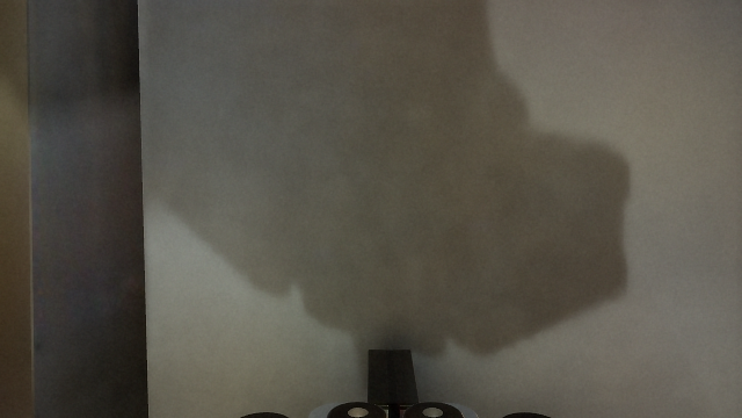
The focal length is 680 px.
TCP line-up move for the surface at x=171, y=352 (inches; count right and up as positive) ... -2.5, 0.0
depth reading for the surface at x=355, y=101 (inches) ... 7.1
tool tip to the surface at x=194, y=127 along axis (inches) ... 1.0
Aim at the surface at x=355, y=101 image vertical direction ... up
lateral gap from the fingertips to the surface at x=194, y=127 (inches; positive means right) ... -2.2
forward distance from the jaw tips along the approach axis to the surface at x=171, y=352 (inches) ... 0.9
